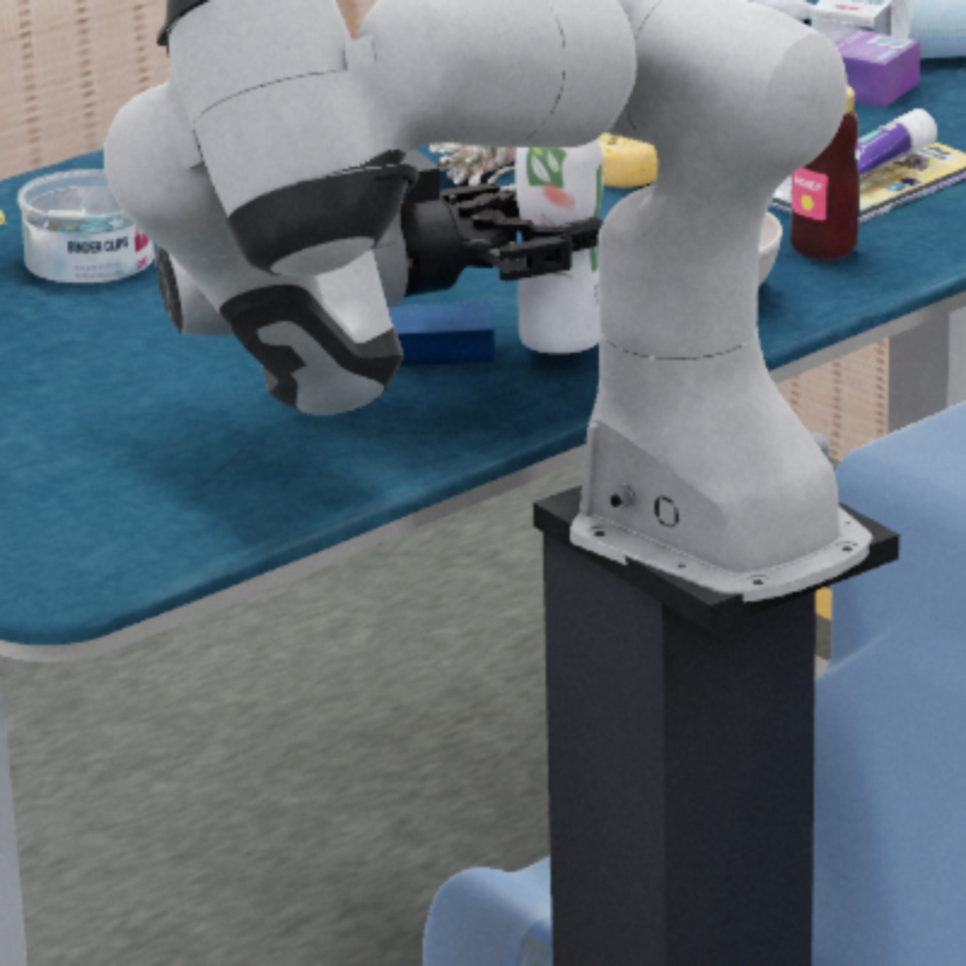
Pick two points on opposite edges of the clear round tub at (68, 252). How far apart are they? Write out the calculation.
Actual span ≈ 4.9 cm
Edges: (84, 282), (88, 224)
Span in pixels = √((88 − 84)² + (282 − 224)²) = 58 px
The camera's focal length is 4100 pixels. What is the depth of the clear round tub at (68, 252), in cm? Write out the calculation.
Distance = focal length × actual span / span in pixels = 4100 × 4.9 / 58 = 346.4 cm
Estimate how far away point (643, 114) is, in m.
2.744
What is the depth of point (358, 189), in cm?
252.3
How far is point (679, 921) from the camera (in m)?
2.981
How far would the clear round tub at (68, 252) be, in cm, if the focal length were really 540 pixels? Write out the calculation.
Distance = focal length × actual span / span in pixels = 540 × 4.9 / 58 = 45.6 cm
